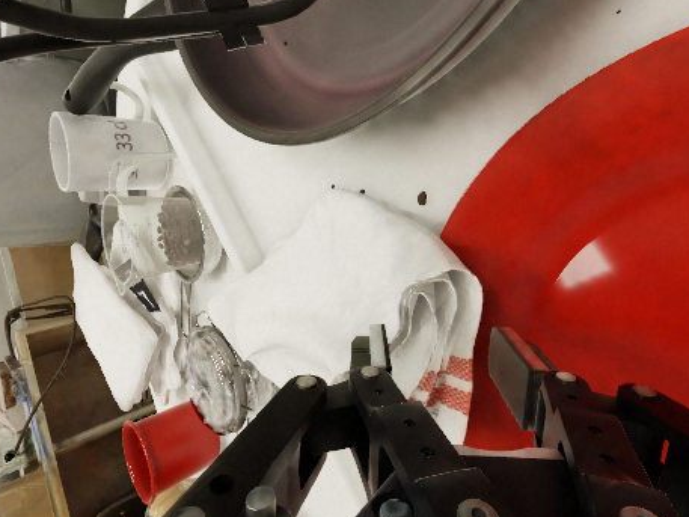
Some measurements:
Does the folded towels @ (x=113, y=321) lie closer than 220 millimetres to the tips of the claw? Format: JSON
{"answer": false}
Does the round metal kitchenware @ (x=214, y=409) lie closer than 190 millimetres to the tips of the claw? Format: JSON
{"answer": false}
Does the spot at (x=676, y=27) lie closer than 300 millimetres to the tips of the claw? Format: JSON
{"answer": true}
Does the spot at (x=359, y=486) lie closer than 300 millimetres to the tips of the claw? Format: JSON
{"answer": true}
